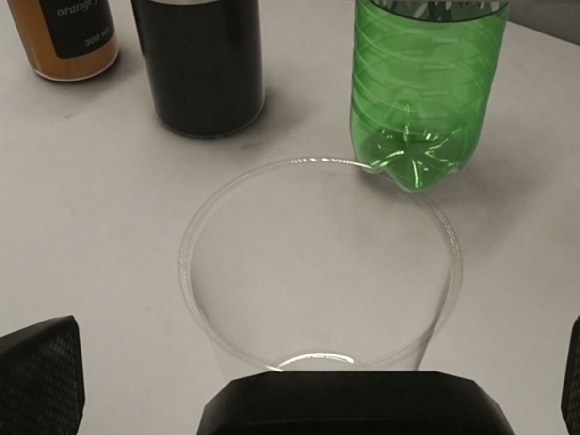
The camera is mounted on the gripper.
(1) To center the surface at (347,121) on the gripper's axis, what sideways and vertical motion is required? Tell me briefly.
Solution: You'd move 1.7 cm right and 2.5 cm up.
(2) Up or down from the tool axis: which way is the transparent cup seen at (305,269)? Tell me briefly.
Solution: Move down.
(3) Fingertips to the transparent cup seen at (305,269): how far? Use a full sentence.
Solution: Right now, the transparent cup seen at (305,269) is 9.3 cm from the gripper tips.
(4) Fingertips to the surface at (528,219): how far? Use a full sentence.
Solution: Right now, the surface at (528,219) is 19.9 cm from the gripper tips.
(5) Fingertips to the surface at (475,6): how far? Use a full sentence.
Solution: Right now, the surface at (475,6) is 15.6 cm from the gripper tips.
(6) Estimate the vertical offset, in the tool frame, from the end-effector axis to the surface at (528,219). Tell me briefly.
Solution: Shift 1.4 cm down.
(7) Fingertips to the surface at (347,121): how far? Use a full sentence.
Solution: Right now, the surface at (347,121) is 23.3 cm from the gripper tips.
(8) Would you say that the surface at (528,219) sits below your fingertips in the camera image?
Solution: No.
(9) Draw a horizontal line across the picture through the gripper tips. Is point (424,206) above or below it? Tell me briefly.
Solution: In the picture, point (424,206) is above the gripper tips.
